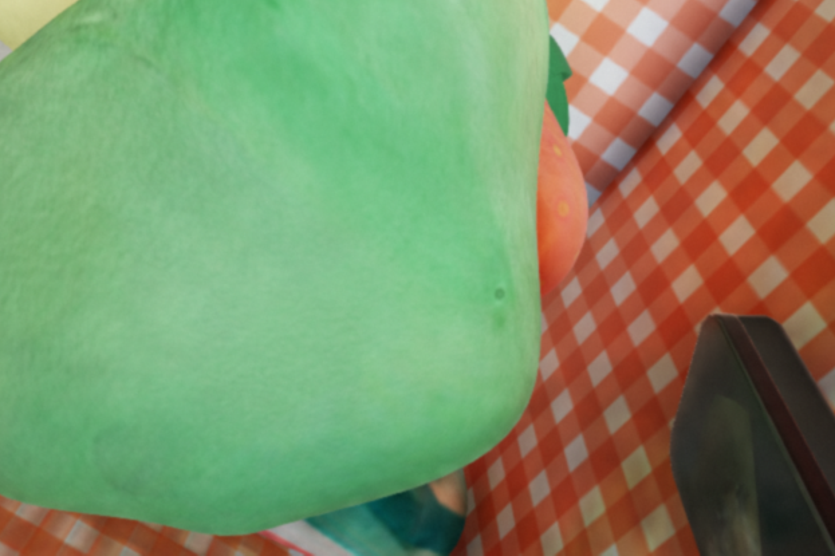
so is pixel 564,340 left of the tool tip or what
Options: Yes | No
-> No
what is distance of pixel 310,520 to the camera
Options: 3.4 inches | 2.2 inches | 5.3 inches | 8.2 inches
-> 5.3 inches
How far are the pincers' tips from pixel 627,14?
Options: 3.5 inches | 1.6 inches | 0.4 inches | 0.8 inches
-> 3.5 inches
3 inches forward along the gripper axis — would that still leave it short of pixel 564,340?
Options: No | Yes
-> No
